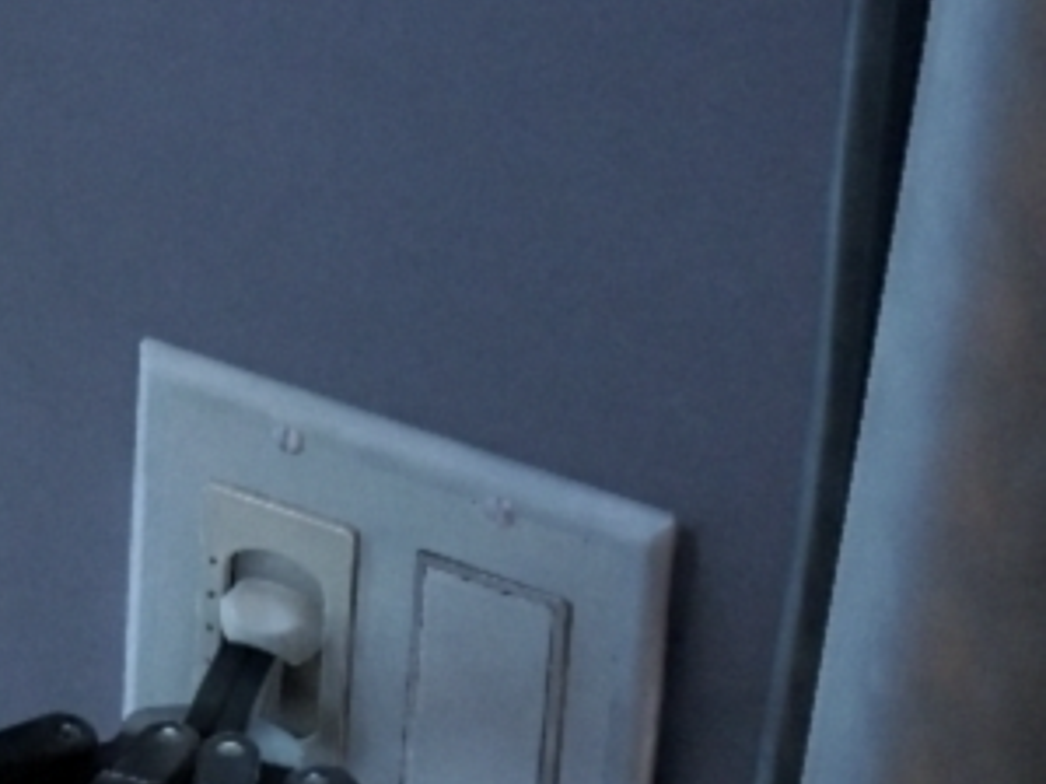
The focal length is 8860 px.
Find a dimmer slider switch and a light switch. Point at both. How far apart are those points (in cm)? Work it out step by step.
Dimmer slider switch: pixel (246, 621), depth ≈ 173.5 cm
Light switch: pixel (460, 743), depth ≈ 173.1 cm
Gap across the image ≈ 4.8 cm
Depth gap = 173.5 − 173.1 = 0.4 cm
Straight-line distance = √(gap across the image² + depth gap²) = √(4.8² + 0.4²) = 4.8 cm
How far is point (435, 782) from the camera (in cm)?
173.8
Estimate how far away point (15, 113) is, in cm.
171.5
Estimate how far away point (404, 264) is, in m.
1.686
